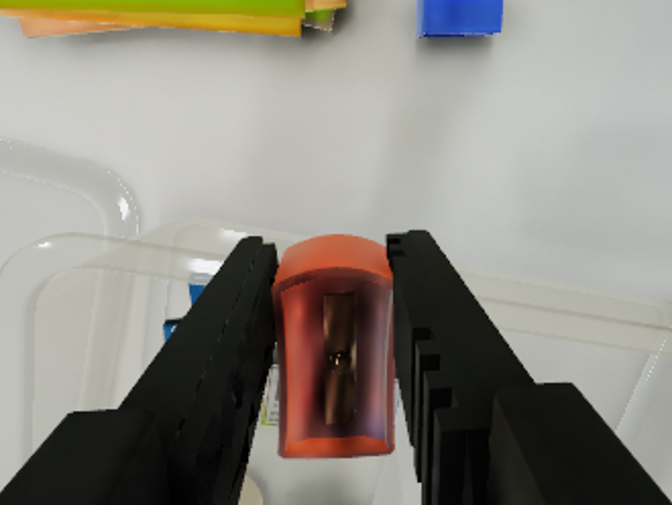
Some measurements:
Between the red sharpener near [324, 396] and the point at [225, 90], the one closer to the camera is the red sharpener near [324, 396].
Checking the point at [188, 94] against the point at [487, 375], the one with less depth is the point at [487, 375].
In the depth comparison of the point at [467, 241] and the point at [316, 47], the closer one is the point at [316, 47].
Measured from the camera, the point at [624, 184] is 14 cm away.
